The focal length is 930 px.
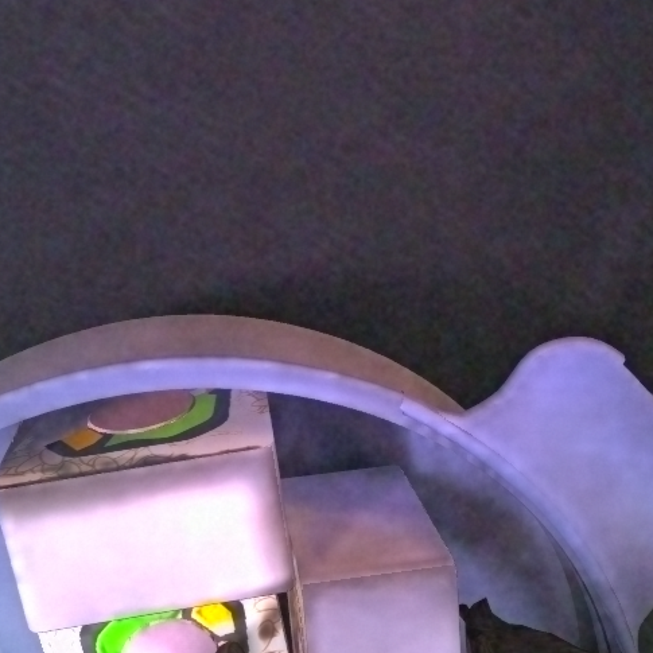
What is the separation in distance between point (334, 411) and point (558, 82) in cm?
6.6

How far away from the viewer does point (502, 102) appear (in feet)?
0.505

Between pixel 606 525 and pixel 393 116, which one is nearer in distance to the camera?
pixel 606 525

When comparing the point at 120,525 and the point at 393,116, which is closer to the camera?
the point at 120,525

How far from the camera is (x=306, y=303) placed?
6.25 inches

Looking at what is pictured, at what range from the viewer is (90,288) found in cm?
15.2

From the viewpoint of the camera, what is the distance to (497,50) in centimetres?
15.1

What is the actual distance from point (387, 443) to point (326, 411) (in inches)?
0.47

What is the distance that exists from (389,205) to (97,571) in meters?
0.075

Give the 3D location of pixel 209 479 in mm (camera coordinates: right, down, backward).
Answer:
(-15, 20, -119)

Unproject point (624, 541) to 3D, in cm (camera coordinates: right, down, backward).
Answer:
(3.8, 2.7, -11.9)

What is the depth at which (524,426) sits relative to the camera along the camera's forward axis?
0.112 m

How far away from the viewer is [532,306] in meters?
0.165

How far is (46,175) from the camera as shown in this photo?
146 mm

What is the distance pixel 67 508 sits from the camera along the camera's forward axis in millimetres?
117

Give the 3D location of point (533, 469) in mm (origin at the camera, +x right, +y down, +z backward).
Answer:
(25, 17, -114)

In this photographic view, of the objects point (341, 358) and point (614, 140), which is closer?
point (341, 358)

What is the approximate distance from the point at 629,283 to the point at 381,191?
1.90 inches

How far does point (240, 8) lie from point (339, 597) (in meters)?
0.089

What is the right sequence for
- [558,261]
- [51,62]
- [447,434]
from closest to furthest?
[447,434] < [51,62] < [558,261]

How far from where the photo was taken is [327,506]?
0.149 metres

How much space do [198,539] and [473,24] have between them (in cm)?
9.1

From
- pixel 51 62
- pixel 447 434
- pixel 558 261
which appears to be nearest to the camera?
pixel 447 434
